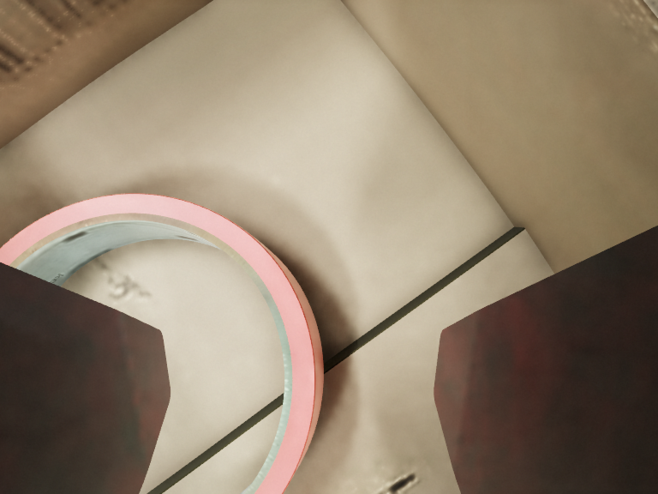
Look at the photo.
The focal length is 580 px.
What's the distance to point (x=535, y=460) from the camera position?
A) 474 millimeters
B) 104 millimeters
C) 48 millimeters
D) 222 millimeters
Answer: C
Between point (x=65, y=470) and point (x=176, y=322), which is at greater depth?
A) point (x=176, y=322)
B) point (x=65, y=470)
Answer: A
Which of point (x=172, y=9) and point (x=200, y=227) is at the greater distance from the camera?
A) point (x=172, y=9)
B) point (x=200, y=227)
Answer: A
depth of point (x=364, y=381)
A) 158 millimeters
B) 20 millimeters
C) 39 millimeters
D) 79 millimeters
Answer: A
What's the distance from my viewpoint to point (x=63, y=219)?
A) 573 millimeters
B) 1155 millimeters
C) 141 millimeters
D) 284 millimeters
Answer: C
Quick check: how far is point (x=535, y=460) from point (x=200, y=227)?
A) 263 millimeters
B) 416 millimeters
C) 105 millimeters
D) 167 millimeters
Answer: C
